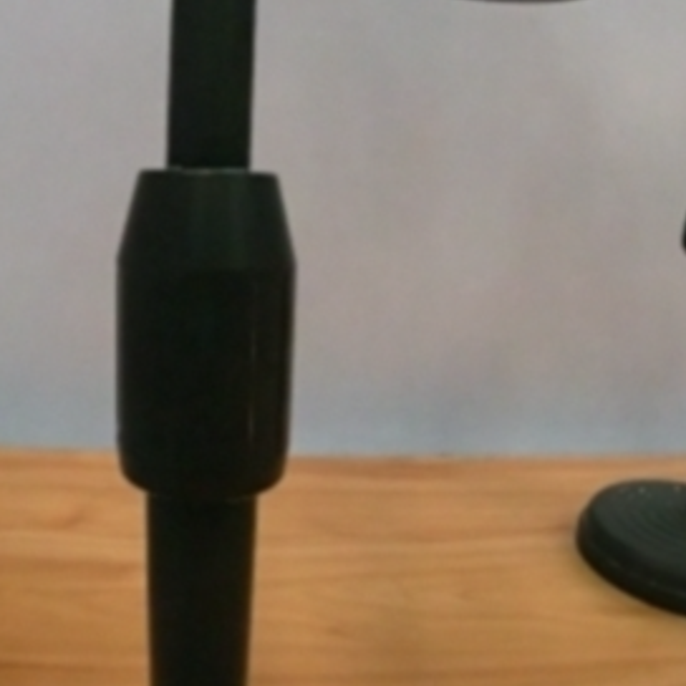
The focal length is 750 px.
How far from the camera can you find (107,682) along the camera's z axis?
0.678ft

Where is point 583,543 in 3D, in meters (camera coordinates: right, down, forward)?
(0.109, 0.086, 0.314)

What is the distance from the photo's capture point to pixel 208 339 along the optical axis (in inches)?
3.50

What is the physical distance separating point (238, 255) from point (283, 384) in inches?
0.74

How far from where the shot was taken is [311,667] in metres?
0.228

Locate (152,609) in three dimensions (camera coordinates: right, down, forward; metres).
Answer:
(-0.028, 0.040, 0.104)

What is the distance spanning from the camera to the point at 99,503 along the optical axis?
0.331 metres

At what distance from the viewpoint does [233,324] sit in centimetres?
9.0

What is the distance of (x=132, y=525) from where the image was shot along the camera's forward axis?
31.3 cm

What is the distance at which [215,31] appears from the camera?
8.7 centimetres

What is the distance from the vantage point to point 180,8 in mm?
87

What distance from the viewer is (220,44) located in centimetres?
8.8

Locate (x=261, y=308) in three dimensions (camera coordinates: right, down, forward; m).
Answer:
(-0.010, -0.004, 0.092)
